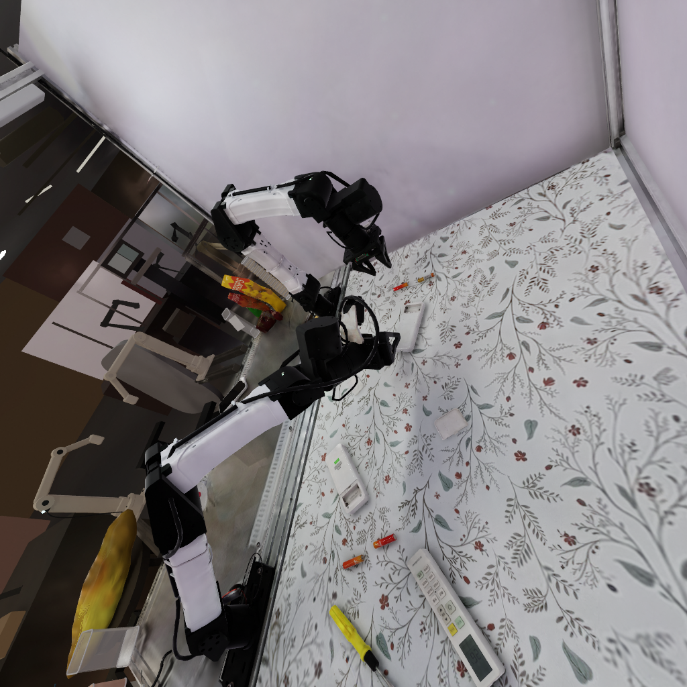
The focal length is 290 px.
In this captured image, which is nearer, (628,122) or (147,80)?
(628,122)

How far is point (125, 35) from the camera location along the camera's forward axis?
0.632m

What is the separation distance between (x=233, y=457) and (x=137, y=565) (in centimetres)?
46.3

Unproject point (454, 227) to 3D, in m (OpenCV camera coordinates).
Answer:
(0.300, -0.313, 0.796)

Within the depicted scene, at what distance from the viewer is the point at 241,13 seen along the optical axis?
1.864ft

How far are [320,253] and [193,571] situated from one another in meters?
0.919

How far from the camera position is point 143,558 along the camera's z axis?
0.946 meters

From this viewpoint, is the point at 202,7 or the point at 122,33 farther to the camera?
the point at 122,33

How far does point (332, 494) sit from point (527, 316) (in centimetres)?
53.0

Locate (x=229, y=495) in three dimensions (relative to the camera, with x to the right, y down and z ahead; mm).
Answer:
(-329, 440, 853)

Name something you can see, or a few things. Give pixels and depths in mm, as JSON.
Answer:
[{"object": "slim white remote control", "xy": [462, 622], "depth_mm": 380}, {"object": "clear box", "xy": [88, 653], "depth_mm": 716}]

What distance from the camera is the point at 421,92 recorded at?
0.619m

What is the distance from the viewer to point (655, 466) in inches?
13.89

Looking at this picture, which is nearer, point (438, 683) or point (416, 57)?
point (438, 683)

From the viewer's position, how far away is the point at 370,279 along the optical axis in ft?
3.077

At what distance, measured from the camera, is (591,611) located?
13.03 inches

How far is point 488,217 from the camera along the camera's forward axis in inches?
28.86

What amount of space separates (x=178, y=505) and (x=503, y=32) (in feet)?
3.090
